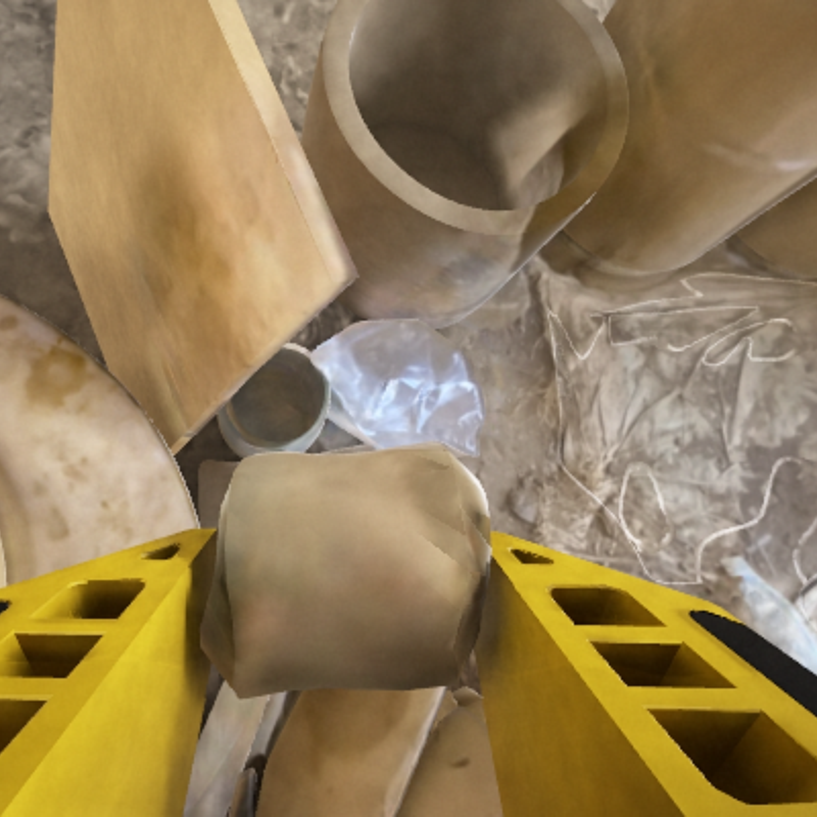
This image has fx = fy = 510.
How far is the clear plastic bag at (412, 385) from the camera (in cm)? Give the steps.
Real size ≈ 16.3 cm
Edges: (304, 374), (481, 392)
Size in the image = sqrt((481 - 304)^2 + (392 - 374)^2) = 178 px
Distance from the camera = focal length * real size / size in the image = 510 * 16.3 / 178 = 46.7 cm
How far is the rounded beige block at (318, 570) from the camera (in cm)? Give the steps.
Real size ≈ 4.3 cm
Edges: (212, 577), (489, 561)
Size in the image = sqrt((489 - 212)^2 + (577 - 561)^2) = 277 px
Distance from the camera = focal length * real size / size in the image = 510 * 4.3 / 277 = 7.9 cm
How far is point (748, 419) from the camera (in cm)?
65.0
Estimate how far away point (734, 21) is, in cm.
39.3
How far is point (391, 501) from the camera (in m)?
0.079
